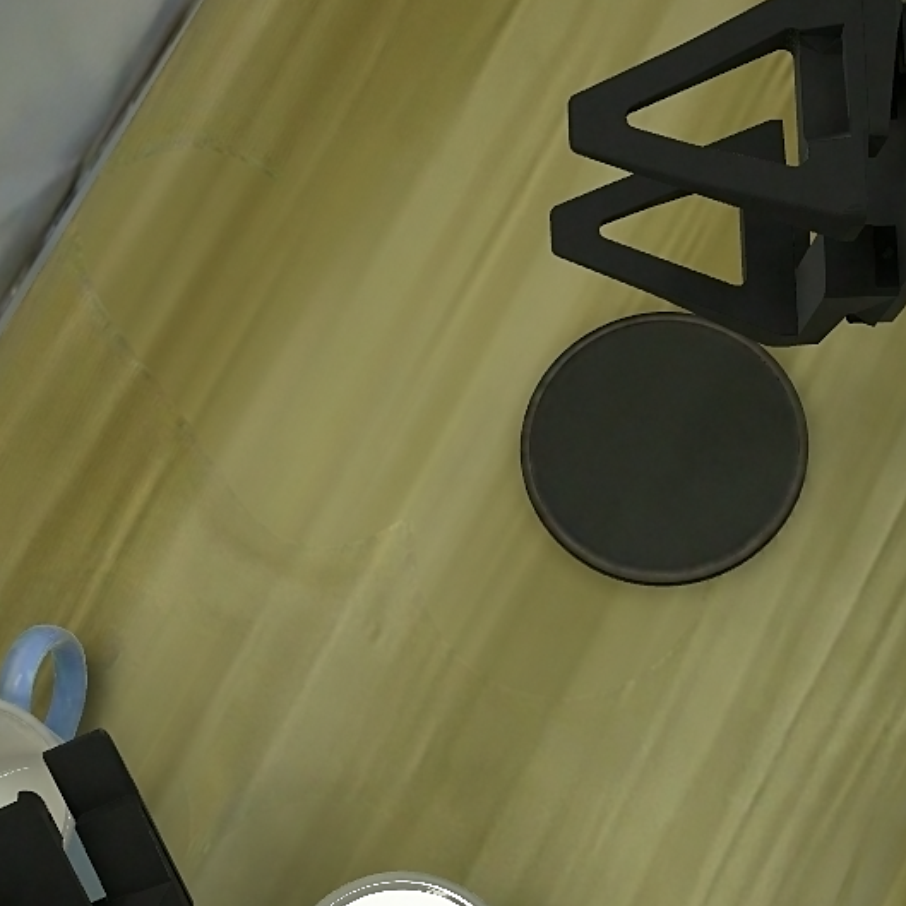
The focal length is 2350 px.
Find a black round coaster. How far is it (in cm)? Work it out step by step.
Location: (697, 475)
Edges: (536, 386), (791, 514)
Apparent size = √((791 - 536)² + (514 - 386)²) = 285 px
Physical size ≈ 11.0 cm
Distance = focal length · physical size / apparent size = 2350 · 11.0 / 285 = 90.7 cm
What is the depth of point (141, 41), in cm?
95.7
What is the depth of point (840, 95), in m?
0.60
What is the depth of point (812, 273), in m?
0.69
